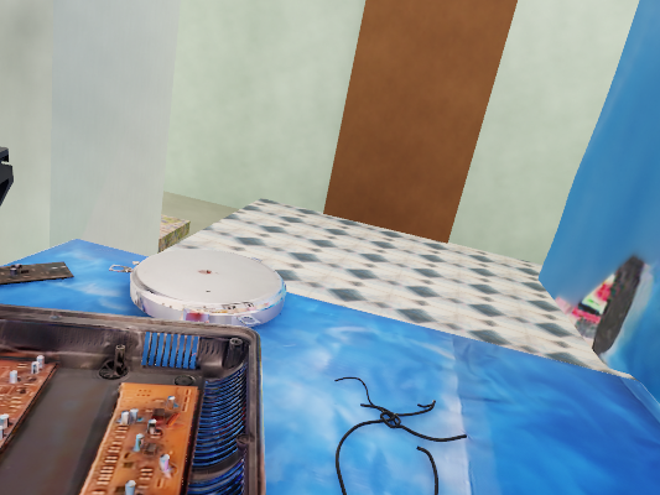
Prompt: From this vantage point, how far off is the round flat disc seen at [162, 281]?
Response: 55.2 cm

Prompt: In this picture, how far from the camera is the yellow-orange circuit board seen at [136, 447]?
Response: 33.2 cm

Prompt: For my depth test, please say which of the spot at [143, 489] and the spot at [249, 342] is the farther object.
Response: the spot at [249, 342]

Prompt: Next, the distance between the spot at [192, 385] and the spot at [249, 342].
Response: 6.2 cm

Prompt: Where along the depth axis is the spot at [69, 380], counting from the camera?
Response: 39.4 cm

